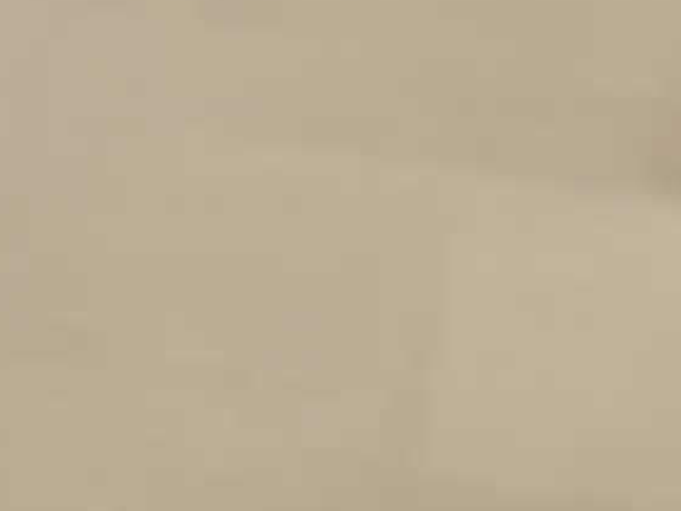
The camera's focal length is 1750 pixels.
* **the surface at (62, 76) → the surface at (473, 444) length:** 2.0 inches
* **the surface at (203, 388) distance from viewpoint:** 6.8 inches
* **lens-to-surface at (473, 444) distance:** 6.8 inches
* **point-to-point distance the surface at (229, 276)–the surface at (215, 81):** 0.7 inches
* **the surface at (215, 81) camera depth:** 6.3 inches
* **the surface at (62, 76) observed depth:** 6.4 inches
